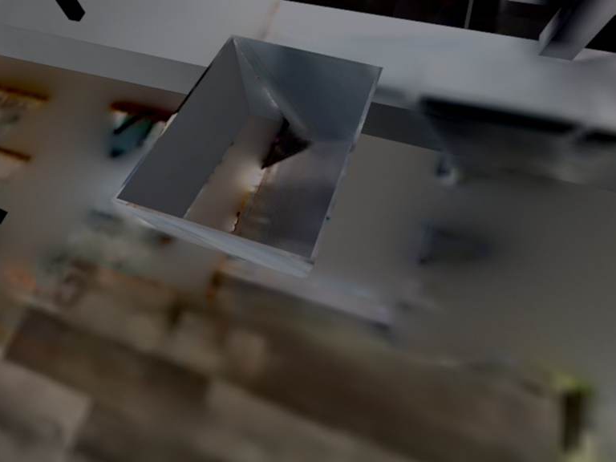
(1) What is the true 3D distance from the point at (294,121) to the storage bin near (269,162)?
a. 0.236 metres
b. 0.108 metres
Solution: b. 0.108 metres
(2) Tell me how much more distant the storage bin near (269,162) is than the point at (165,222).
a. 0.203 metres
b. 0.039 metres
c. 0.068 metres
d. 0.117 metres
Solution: a. 0.203 metres
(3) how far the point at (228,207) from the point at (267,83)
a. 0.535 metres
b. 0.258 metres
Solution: b. 0.258 metres
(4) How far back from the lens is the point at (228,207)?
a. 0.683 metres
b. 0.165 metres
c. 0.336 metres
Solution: a. 0.683 metres
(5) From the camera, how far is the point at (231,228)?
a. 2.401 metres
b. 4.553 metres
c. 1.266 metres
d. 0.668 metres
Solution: d. 0.668 metres
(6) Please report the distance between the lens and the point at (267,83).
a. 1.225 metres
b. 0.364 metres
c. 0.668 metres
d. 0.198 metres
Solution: c. 0.668 metres
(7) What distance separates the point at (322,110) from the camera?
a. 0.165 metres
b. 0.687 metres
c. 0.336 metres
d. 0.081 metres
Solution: b. 0.687 metres
